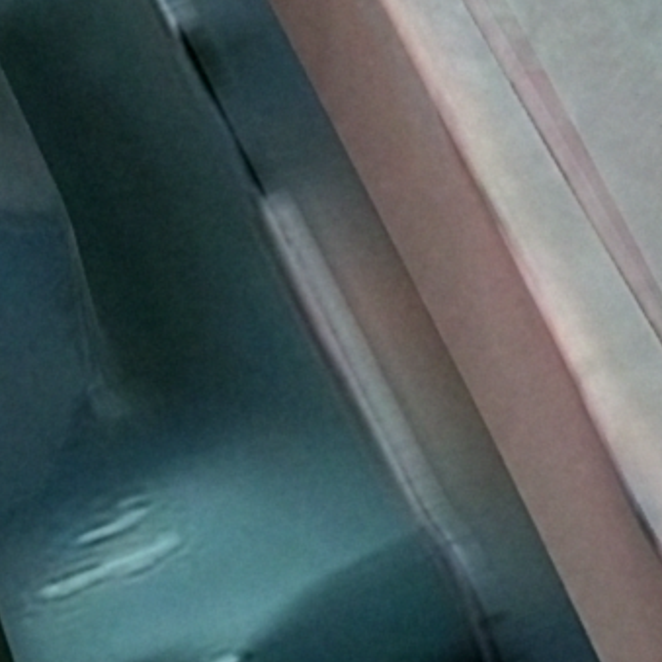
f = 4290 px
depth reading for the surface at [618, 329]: 136 cm
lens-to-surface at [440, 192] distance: 148 cm
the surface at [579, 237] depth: 138 cm
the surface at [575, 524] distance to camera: 146 cm
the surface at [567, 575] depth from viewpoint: 151 cm
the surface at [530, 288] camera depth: 138 cm
